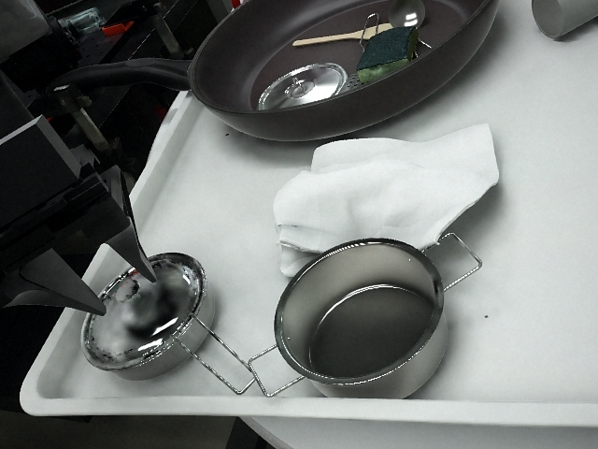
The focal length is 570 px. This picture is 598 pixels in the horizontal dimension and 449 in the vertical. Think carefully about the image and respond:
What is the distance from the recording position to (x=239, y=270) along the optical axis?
1.426 ft

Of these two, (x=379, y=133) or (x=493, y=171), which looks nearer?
(x=493, y=171)

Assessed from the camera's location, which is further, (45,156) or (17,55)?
(17,55)

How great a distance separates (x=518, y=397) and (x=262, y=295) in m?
0.185

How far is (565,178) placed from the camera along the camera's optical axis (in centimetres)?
37.5

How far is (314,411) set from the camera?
0.967 ft

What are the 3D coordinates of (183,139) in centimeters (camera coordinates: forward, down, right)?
(59.1, -8.8, -12.0)

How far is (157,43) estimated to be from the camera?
0.772m

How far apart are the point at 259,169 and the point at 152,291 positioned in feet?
0.550

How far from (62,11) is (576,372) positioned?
3.378 feet

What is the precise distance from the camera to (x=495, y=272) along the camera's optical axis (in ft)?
1.134

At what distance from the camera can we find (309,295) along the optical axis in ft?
1.176

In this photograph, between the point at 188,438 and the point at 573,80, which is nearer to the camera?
the point at 573,80

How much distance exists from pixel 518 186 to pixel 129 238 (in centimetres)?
25.5

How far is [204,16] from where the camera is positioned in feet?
5.772

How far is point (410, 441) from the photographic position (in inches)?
11.79

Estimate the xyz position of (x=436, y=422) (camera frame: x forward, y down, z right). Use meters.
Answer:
(0.268, 0.093, 0.065)
